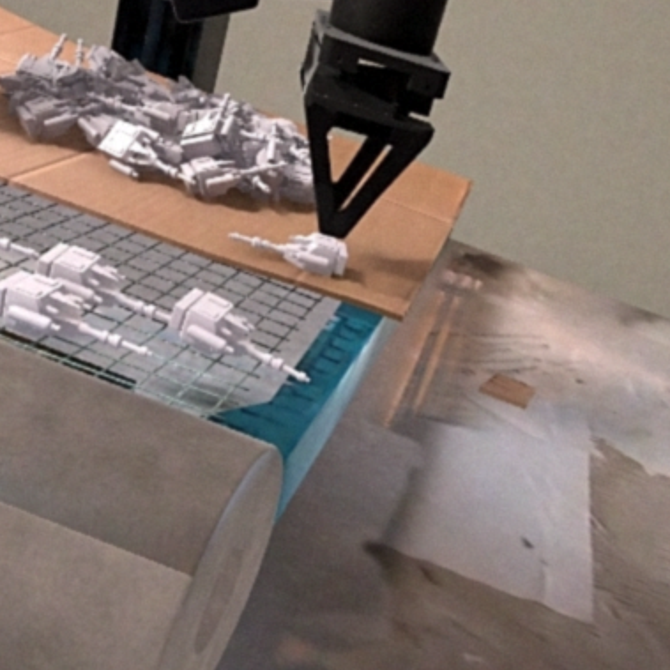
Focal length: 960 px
How much distance separates the camera from the big grey cylinder at (69, 488) (meters)? Answer: 0.246 metres.
what is distance between the big grey cylinder at (69, 488) and point (246, 280)
Give it in meters. Answer: 0.439 metres.
How far are point (425, 135) and point (317, 324) from each other (meters)? Answer: 0.181 metres.
Which has the larger distance to the camera, point (317, 324) or point (43, 34)? Answer: Point (43, 34).
At what distance from the camera does point (246, 280) appear (meters)? Answer: 0.678 metres.
Does point (195, 525) appear closer to the camera than point (92, 292) in this picture? Return a boolean. Answer: True
